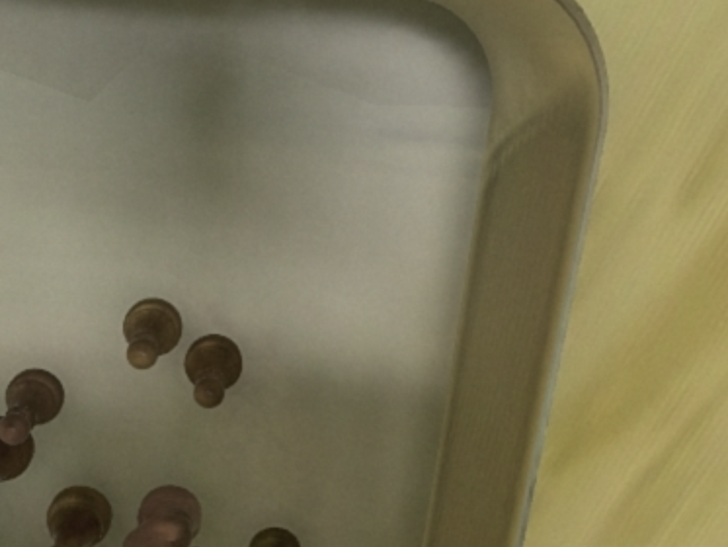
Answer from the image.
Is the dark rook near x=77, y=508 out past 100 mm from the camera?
Yes.

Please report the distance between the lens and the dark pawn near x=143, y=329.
~157 mm.

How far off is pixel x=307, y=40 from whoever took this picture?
~155 mm.

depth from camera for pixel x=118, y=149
~156 mm.

